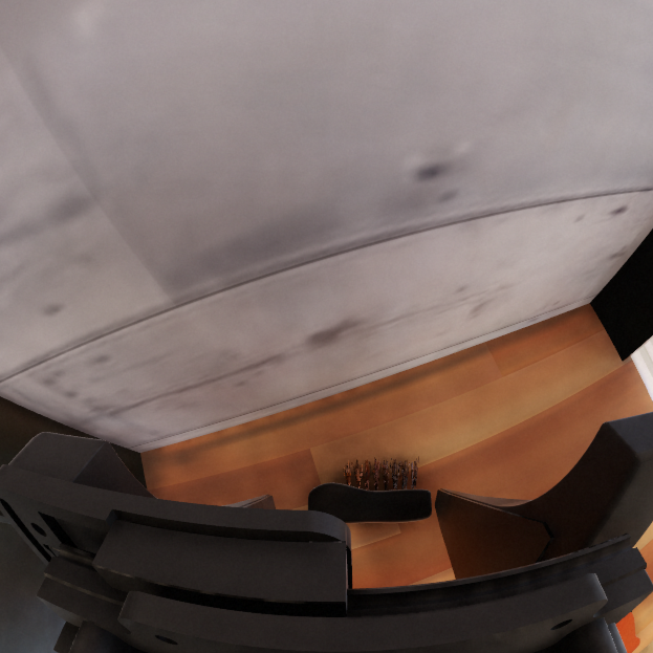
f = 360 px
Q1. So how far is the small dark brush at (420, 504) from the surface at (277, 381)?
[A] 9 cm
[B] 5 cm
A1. A

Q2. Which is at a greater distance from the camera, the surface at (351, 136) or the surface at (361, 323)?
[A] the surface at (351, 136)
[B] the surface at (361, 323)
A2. B

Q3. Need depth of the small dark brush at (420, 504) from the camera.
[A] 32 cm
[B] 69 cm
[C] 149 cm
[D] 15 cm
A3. D

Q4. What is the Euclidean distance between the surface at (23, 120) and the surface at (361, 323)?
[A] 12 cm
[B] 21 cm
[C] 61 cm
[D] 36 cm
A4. A

